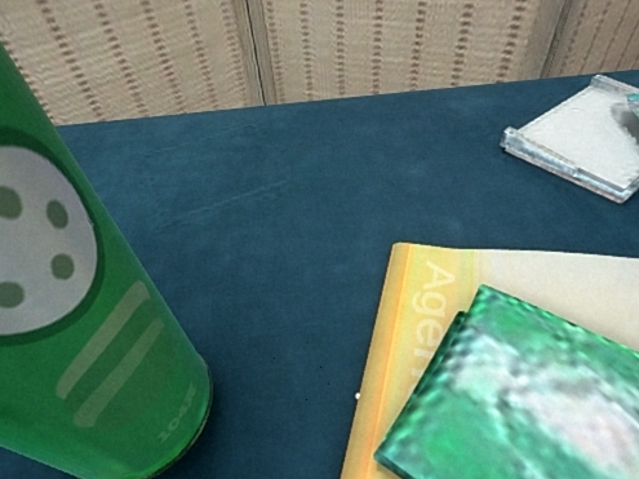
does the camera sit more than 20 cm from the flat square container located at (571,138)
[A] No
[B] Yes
B
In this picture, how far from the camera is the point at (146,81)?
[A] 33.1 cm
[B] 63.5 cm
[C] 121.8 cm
B
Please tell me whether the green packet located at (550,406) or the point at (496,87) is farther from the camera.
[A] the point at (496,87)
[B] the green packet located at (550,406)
A
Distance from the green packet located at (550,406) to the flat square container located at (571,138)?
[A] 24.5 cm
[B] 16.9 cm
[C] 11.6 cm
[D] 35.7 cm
A
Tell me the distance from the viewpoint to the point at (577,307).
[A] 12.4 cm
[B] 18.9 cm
B
